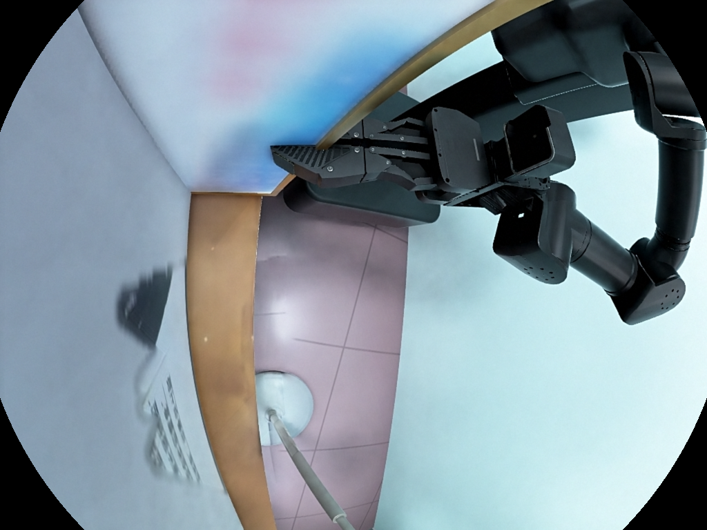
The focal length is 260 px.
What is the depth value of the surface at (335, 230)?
115.7 cm.
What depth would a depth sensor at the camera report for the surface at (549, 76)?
31.5 cm.
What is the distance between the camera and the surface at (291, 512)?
101.4 cm.
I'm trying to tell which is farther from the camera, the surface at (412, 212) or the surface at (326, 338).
The surface at (326, 338).
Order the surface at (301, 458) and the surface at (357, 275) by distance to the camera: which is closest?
The surface at (301, 458).
